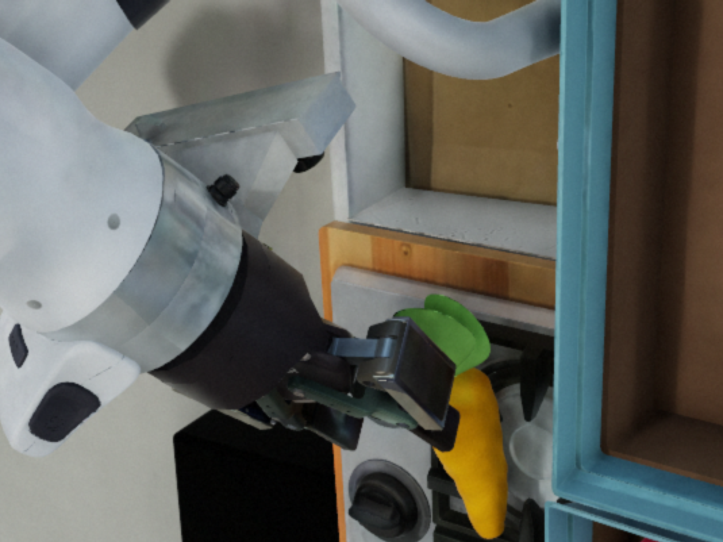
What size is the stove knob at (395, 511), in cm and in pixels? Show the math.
Actual size ≈ 4.2 cm
Endpoints: (355, 491), (417, 522)
Size in pixels = √((417 - 355)² + (522 - 491)²) = 69 px
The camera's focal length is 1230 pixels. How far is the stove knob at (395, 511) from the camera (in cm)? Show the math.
Depth = focal length × actual size / size in pixels = 1230 × 4.2 / 69 = 74.9 cm
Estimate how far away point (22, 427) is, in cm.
49.4
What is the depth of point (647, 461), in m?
0.50
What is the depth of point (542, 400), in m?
0.66
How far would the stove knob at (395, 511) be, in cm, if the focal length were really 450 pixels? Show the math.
Depth = focal length × actual size / size in pixels = 450 × 4.2 / 69 = 27.4 cm
